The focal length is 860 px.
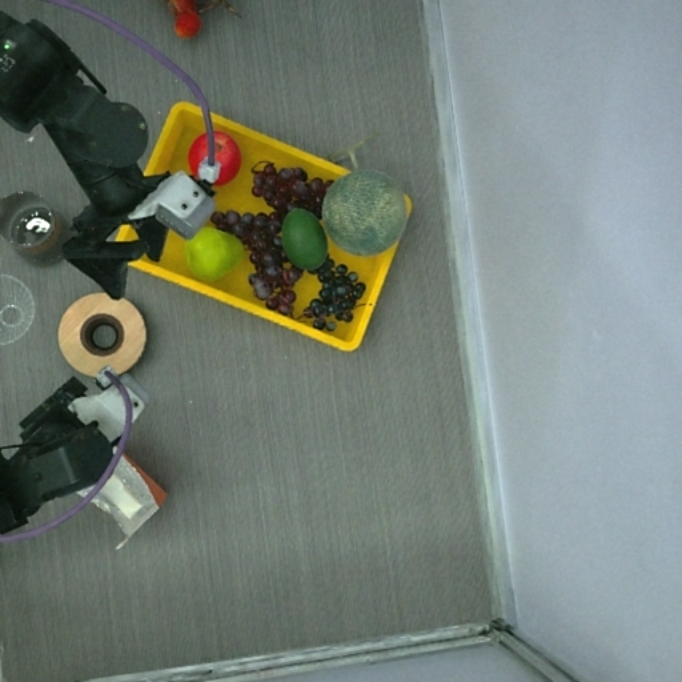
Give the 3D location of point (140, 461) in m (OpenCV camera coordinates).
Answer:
(-0.290, 0.174, 1.241)

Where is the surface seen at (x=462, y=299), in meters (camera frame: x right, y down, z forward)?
(0.191, -0.066, 1.348)

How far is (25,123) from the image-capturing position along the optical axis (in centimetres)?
77.4

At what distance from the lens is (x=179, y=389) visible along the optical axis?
1258 millimetres

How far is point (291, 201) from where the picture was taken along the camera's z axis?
49.92 inches

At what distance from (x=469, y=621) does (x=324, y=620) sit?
0.220 meters

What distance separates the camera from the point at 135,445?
4.075 ft

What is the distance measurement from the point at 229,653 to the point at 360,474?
1.039 feet

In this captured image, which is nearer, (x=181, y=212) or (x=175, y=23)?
(x=181, y=212)

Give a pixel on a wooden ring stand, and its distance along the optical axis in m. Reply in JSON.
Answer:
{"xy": [121, 317], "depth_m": 1.227}

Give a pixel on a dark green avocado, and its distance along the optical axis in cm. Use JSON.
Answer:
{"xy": [300, 223], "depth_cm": 120.5}

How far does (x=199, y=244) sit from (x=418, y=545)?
550 millimetres

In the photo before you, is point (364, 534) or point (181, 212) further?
point (364, 534)

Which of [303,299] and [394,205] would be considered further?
[303,299]

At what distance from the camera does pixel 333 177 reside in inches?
50.11

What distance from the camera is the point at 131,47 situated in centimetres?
129.0

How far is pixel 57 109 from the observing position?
745mm

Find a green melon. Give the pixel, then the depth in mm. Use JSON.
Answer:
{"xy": [366, 227], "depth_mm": 1174}

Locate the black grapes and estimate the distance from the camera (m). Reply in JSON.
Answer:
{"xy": [328, 295], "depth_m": 1.255}

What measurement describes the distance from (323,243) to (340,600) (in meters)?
0.523

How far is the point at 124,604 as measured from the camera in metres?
1.221
